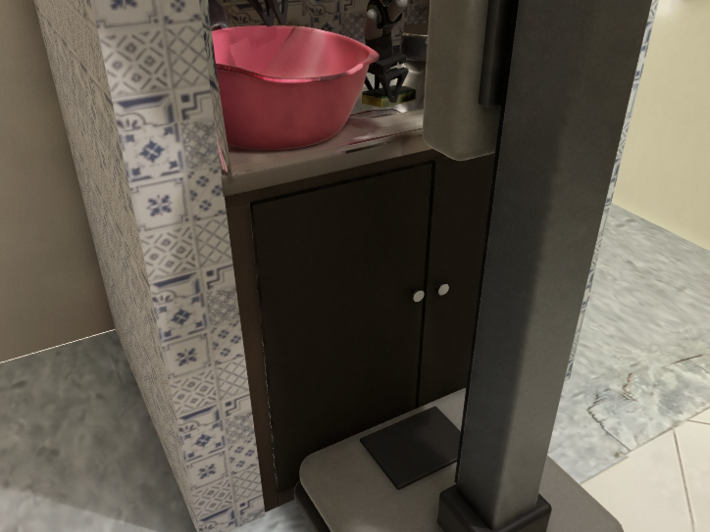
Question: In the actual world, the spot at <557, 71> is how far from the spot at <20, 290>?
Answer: 1.61 meters

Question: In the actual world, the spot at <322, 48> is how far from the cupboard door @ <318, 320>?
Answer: 0.52 meters

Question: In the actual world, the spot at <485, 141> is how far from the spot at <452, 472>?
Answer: 0.73 meters

